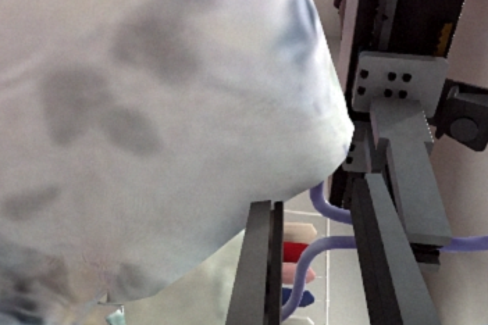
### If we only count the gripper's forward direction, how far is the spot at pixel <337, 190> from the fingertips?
9.3cm

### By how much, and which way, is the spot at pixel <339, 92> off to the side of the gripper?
right: 0.5cm

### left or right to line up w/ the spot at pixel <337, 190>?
right

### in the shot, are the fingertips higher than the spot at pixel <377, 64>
no

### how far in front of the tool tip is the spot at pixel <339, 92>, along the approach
0.7cm

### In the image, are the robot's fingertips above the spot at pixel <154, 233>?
yes

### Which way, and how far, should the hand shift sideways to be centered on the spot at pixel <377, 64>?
right: 3.0cm

